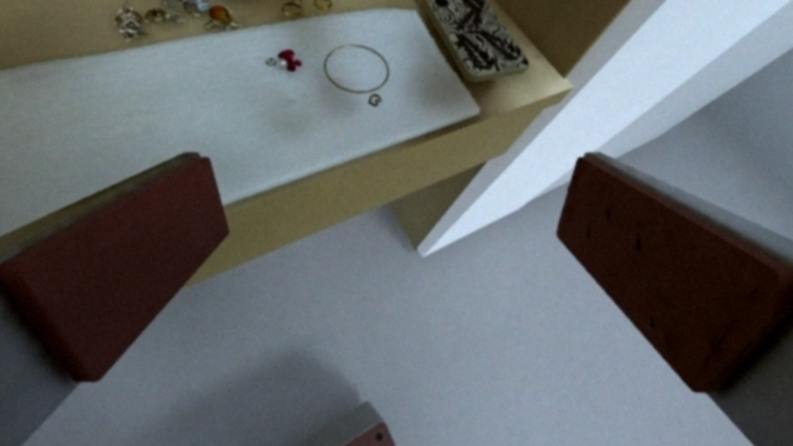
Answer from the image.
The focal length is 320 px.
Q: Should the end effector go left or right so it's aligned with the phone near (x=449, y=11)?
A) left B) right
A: B
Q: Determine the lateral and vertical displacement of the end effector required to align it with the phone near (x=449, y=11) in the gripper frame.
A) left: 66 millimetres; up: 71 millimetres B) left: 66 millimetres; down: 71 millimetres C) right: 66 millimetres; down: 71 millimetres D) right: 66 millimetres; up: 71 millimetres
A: D
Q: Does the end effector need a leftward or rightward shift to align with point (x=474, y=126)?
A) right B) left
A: A
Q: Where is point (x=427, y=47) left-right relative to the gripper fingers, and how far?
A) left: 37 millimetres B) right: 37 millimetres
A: B
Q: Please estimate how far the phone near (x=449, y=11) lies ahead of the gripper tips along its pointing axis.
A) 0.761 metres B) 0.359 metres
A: B
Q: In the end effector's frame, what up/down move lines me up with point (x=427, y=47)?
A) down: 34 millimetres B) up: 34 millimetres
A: B
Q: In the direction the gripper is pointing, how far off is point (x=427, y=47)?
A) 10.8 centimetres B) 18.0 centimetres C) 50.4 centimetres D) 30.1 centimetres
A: D
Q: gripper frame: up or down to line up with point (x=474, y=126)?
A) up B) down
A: B
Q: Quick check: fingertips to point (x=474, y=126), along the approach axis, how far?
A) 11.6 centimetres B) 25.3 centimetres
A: B
